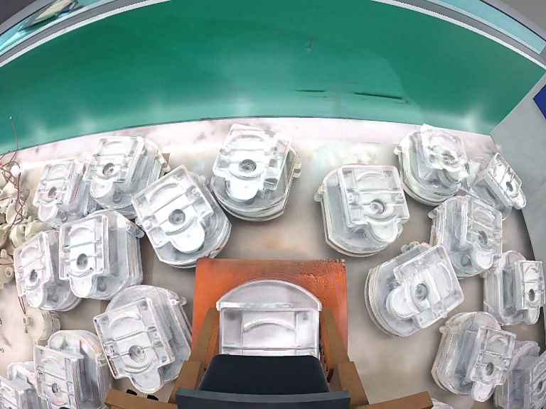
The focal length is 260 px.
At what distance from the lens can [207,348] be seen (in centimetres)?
9.3

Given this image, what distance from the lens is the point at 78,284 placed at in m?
0.134

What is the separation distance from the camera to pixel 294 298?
135mm

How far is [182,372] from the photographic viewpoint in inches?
3.01

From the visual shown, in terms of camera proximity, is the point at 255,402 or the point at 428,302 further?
the point at 428,302

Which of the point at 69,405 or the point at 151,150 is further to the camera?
the point at 151,150

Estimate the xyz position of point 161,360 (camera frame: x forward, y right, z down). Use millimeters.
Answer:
(122, -66, 92)

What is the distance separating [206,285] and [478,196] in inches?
9.92

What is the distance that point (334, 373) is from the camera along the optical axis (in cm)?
8.3

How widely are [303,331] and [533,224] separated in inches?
11.25

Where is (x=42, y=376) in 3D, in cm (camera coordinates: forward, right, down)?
(10.4, -17.1, 12.8)

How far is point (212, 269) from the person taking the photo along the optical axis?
0.532 ft

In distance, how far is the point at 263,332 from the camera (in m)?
0.107

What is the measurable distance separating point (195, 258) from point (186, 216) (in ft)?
0.099

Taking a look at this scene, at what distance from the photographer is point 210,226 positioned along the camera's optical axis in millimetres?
178

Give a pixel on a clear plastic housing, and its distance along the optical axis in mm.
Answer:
(469, 339), 140 mm

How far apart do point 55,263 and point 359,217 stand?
24.0cm

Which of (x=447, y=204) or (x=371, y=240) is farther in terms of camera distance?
(x=447, y=204)
